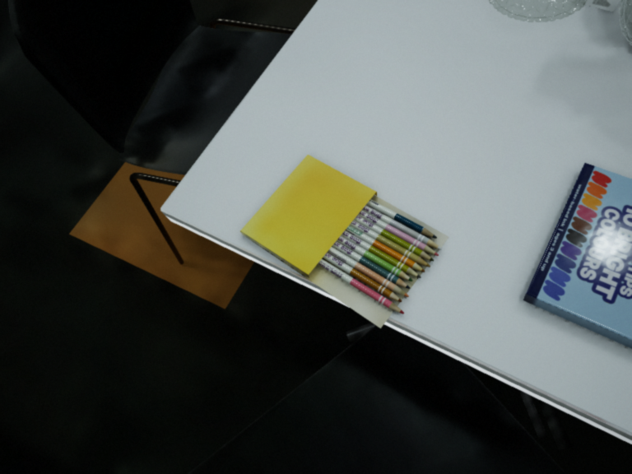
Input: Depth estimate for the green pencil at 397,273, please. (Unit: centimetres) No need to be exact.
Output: about 47cm
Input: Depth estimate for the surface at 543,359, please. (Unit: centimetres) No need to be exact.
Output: about 42cm
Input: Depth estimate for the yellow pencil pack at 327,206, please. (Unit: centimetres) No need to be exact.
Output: about 52cm
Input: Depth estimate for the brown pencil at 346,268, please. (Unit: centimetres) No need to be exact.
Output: about 48cm
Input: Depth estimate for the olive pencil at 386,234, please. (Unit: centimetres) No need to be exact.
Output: about 49cm
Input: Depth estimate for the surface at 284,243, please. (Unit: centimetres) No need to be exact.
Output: about 50cm
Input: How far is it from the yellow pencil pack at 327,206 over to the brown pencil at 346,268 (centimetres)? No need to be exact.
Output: about 8cm
